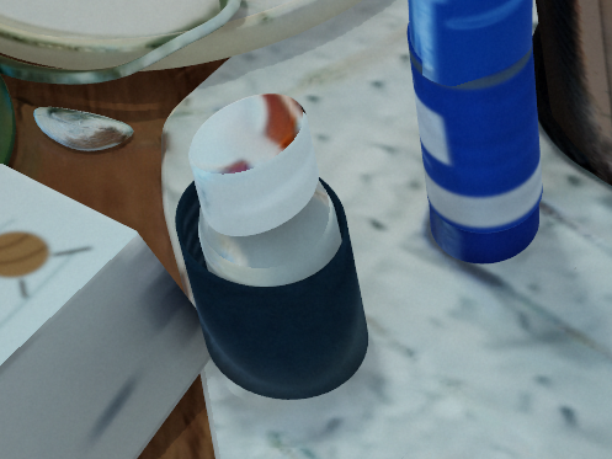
How far is the blue glue stick near (x=483, y=187) from where the picture was taken in centimeters? Reply in plain English. Roughly 62.2 cm from the viewpoint.
From where this photo was taken, how far away is pixel (x=282, y=58) in centimeters? Reply in plain English. I'd say 69.8 cm.
Find the distance between pixel (x=173, y=116) and the camera. Report lengths in centimeters. Reply in plain English. Close to 68.9 cm.
Looking at this photo, what's the depth of pixel (x=382, y=393) in centimeters? Reply in plain English. About 62.5 cm from the camera.
Depth to pixel (x=536, y=394), please. Report lengths in centimeters. Reply in plain English. That's 62.0 cm.
how far away is pixel (x=496, y=220) from the camera in this shot
Report lengths in centimeters. Reply in plain English. Roughly 63.3 cm.
Depth of pixel (x=432, y=310) from the viewer in centimeters? Reply in plain English. Approximately 63.9 cm.
